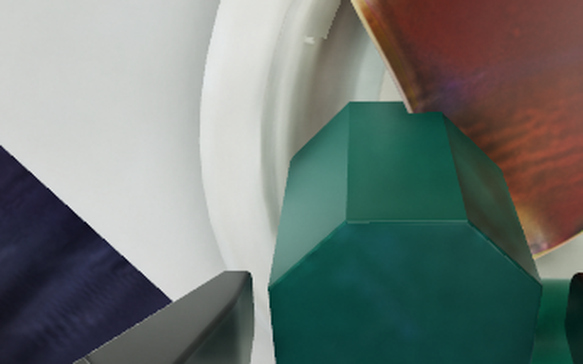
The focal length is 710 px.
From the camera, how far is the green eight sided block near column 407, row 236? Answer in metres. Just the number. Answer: 0.092
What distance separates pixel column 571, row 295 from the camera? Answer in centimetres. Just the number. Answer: 10.3
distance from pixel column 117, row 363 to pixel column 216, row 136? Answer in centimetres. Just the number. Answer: 5.7
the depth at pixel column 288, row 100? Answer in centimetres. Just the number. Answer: 12.7
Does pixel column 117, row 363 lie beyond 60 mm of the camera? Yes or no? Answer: Yes
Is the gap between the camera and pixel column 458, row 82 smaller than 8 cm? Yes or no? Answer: No
